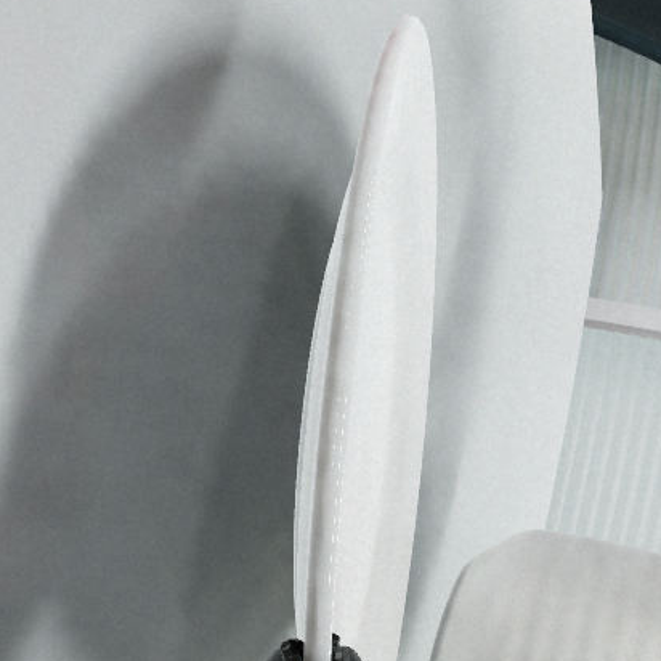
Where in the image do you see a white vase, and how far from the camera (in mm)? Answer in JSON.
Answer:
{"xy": [535, 632], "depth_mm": 226}

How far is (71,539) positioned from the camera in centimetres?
11.8

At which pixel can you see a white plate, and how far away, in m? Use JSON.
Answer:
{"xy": [381, 225], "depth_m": 0.155}

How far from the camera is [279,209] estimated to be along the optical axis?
0.561ft

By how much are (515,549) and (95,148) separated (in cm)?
19.8

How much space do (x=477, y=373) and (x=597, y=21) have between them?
2.436ft

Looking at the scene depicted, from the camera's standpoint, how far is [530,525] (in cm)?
78.8

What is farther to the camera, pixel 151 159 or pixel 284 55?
pixel 284 55

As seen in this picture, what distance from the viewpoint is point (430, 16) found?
251 mm

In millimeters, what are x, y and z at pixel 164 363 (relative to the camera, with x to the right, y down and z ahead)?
(-29, 6, 138)

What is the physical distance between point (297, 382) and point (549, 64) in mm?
388

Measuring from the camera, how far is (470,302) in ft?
1.178

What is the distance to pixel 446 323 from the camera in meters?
0.322

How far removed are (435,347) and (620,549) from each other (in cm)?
10.5

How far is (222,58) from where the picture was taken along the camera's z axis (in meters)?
0.140

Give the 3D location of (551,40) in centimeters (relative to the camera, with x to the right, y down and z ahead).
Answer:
(14.4, -19.1, 49.5)

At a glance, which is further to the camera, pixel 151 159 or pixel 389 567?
pixel 389 567

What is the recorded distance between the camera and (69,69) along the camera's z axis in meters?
0.104
